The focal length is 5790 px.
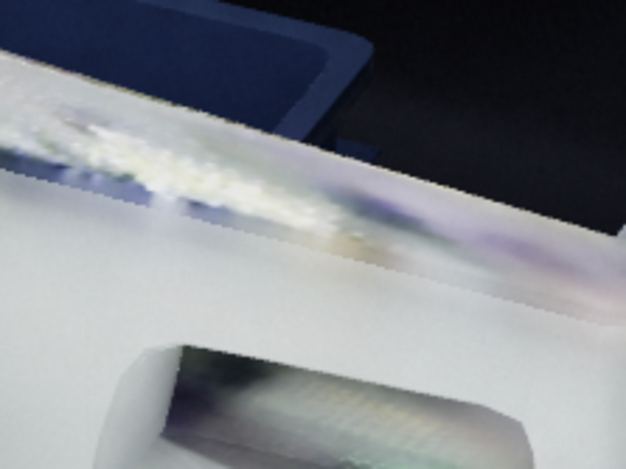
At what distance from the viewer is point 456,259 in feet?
10.515

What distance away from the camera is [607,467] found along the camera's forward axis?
3.207 meters

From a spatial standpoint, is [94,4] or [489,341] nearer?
[489,341]

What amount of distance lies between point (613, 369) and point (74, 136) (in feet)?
1.163

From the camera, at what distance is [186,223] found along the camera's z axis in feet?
10.663

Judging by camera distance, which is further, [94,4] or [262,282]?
[94,4]

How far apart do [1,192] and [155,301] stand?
10.8 cm

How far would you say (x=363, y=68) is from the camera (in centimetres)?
417.0

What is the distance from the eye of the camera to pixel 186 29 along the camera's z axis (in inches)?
166.88

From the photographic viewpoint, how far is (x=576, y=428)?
10.506ft

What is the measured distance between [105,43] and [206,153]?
3.251 ft

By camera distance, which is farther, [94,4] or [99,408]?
[94,4]

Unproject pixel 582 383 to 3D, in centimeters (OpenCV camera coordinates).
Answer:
(14.8, 8.2, 318.5)

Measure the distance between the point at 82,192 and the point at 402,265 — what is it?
0.643 ft

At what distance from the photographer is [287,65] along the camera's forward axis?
421.8 centimetres

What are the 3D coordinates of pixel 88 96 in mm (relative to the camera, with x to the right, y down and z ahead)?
(-130, -80, 3346)

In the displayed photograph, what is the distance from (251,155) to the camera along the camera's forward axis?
329.3cm

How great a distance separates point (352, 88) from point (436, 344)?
95.8cm

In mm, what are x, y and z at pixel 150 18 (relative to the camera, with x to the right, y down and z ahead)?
(-120, -159, 4247)

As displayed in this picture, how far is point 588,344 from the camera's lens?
3169 mm

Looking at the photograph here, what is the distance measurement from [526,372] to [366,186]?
0.500ft
